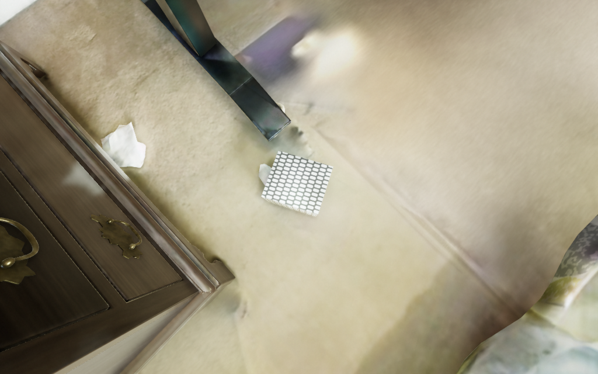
far object the dresser drawer at (122, 259) vs the crumpled tissue at (115, 145): the crumpled tissue
depth at pixel (68, 113): 0.574 m
lens-to-pixel (178, 267) distance: 0.448 m
pixel (30, 318)-pixel (125, 224) closer to camera: pixel (30, 318)
